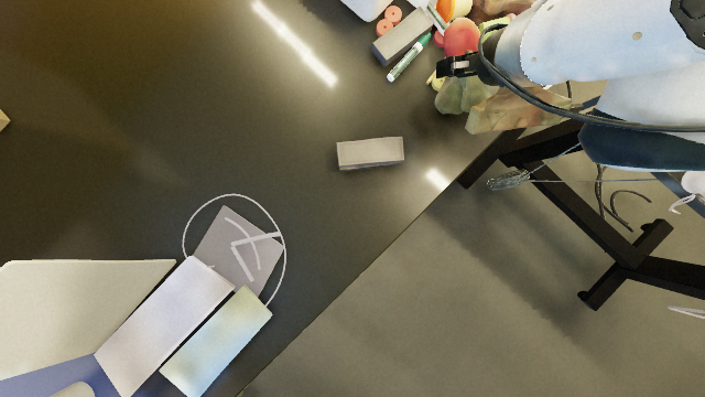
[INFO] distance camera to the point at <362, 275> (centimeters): 118.7
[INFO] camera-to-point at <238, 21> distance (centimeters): 47.9
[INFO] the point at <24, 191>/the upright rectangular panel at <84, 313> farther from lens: point at <24, 191>
